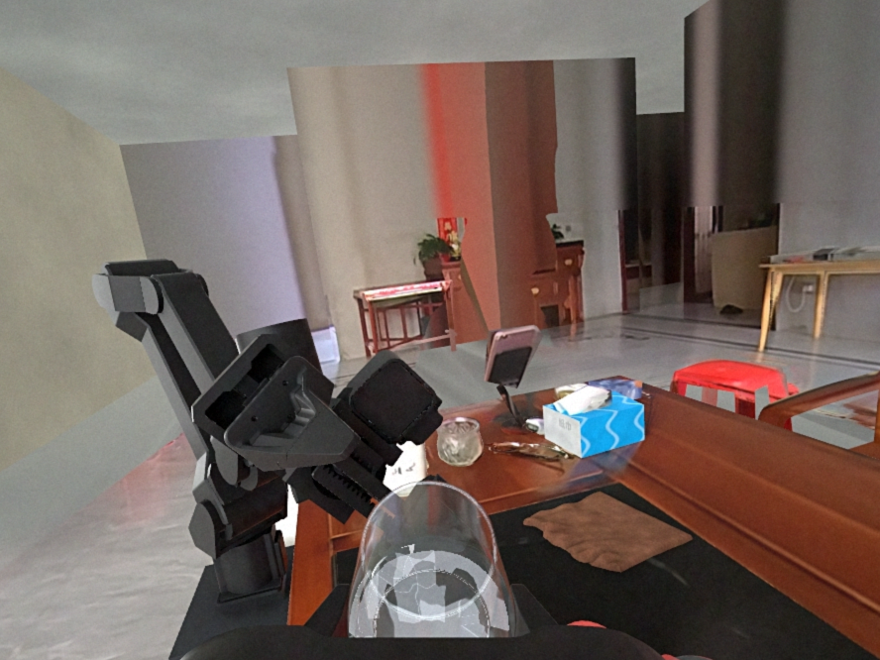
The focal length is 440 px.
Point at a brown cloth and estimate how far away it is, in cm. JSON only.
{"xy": [613, 547], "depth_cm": 48.4}
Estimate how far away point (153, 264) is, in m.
0.488
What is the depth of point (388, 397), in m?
0.300
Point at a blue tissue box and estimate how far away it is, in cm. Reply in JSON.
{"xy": [609, 413], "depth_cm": 70.9}
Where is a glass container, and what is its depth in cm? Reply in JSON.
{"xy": [455, 441], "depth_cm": 70.9}
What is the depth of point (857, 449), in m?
1.216
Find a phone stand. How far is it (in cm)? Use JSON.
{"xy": [522, 345], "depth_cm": 86.0}
